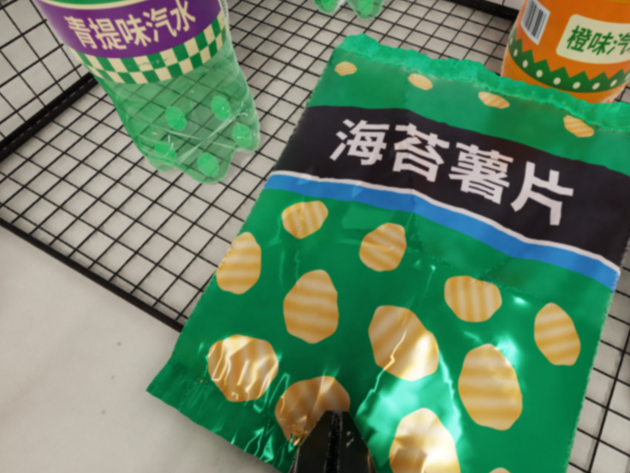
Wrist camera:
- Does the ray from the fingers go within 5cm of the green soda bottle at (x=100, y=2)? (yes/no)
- No.
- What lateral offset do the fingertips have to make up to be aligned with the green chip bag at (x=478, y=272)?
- Right by 4.7cm.
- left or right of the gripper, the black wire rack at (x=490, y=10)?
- Right.
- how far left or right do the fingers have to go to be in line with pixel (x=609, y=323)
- Right by 10.9cm.
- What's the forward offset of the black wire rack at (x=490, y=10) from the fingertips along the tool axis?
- About 22.6cm.
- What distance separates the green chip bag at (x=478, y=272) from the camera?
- About 13.1cm.
